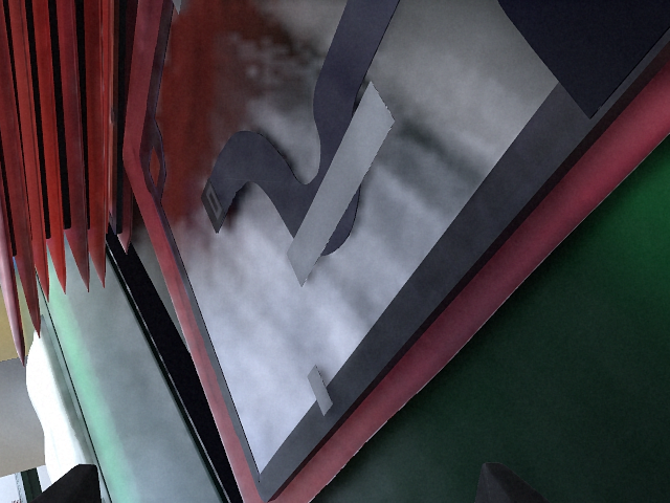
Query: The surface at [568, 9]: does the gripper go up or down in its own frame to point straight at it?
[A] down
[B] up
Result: B
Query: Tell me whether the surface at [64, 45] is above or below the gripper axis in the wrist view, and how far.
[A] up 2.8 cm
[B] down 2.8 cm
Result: A
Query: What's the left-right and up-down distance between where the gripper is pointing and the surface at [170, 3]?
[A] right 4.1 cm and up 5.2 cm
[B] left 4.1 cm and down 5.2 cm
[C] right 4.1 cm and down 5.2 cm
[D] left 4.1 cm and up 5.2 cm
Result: D
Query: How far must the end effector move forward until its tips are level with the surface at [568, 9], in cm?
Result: 1.7 cm.
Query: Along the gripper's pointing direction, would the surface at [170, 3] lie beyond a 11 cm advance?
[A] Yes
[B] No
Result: A
